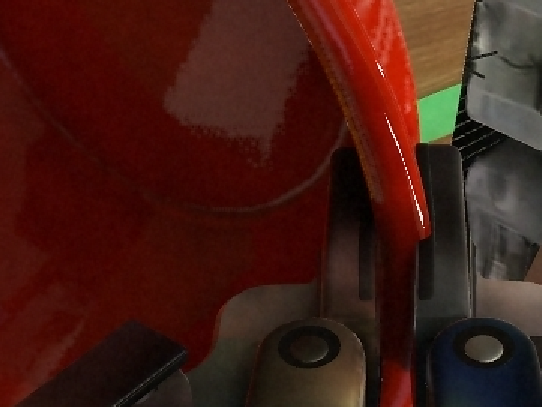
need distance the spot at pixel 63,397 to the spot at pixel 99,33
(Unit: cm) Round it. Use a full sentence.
distance from the spot at pixel 63,397 to the spot at pixel 99,33 is roughly 12 centimetres
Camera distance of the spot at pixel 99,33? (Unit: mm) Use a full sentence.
Along the camera's viewing axis, the spot at pixel 99,33 is 234 millimetres out.
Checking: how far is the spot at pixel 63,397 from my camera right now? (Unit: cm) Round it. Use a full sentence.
The spot at pixel 63,397 sits 13 centimetres from the camera.
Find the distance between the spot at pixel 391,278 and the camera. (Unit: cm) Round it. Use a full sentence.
The distance from the camera to the spot at pixel 391,278 is 16 centimetres.
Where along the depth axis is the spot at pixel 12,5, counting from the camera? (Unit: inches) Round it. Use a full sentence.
The range from the camera to the spot at pixel 12,5 is 10 inches.
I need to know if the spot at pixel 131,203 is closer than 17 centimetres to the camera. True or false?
false
